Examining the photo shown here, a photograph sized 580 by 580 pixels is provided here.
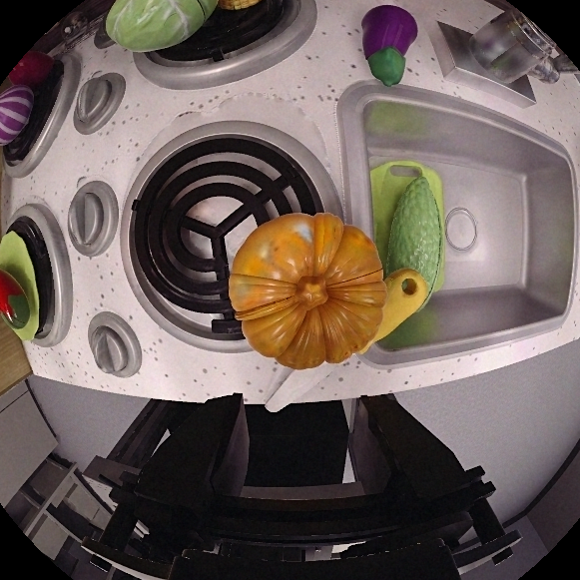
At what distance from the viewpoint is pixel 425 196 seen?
0.477ft

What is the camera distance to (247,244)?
0.275 ft

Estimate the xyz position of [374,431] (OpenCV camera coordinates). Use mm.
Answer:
(24, 40, 59)

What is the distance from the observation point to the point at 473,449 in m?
0.87

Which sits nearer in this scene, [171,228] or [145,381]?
[171,228]

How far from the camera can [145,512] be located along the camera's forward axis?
0.03 m

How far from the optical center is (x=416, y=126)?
0.451 feet

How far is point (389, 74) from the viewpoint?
0.332ft

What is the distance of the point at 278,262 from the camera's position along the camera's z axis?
7.8 cm

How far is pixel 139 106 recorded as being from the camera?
116 millimetres

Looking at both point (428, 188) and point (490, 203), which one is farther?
point (490, 203)

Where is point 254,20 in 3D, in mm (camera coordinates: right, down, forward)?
(-24, -168, 88)

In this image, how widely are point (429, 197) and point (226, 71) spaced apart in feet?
0.51

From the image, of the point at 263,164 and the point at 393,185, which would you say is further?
the point at 393,185

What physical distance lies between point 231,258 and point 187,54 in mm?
137

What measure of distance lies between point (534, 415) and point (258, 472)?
1.66m

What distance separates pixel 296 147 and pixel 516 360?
24.5 cm
